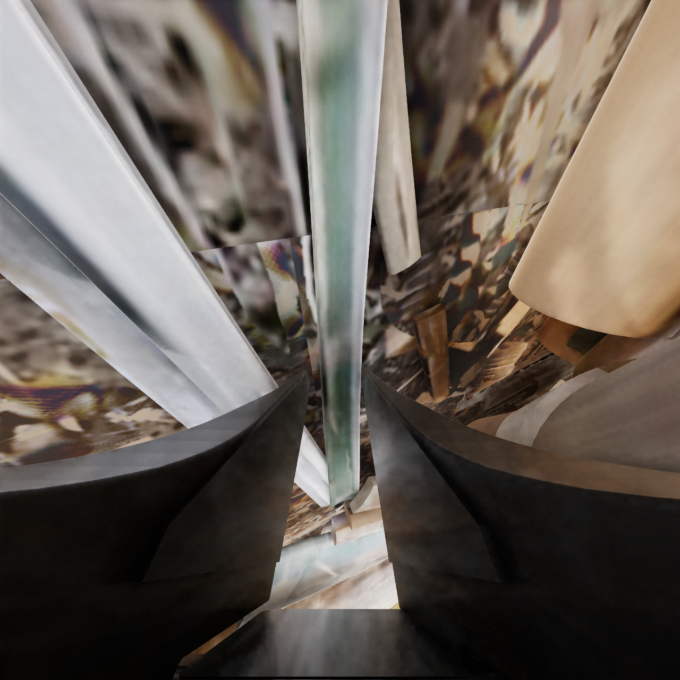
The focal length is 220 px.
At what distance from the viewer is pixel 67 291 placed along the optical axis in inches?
2.62

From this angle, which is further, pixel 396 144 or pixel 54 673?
pixel 396 144

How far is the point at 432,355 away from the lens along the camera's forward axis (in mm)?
181

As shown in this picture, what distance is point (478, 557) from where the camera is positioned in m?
0.025

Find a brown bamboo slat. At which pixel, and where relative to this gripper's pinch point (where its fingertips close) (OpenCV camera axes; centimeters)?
(431, 362), offset (8.1, 0.0, 7.0)

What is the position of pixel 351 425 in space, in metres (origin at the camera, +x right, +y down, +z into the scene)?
(0.007, 0.055, 0.138)

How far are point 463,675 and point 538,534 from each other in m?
0.031

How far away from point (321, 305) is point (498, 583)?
0.080m

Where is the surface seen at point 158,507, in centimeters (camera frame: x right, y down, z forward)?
(-2.1, 1.9, 2.5)

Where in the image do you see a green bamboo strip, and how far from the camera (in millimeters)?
(341,133), 63 millimeters

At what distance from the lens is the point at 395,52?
0.070 metres

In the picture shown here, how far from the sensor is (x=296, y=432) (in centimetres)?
8.9

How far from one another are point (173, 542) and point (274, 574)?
0.276 meters

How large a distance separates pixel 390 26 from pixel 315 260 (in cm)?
7.1

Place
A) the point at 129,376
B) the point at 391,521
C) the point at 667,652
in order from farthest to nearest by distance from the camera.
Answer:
the point at 129,376 > the point at 391,521 > the point at 667,652

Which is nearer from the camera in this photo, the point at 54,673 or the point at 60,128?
the point at 54,673

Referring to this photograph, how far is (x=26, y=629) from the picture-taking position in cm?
1.5

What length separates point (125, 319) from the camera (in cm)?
7.7

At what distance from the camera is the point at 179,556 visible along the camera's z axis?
0.027 metres
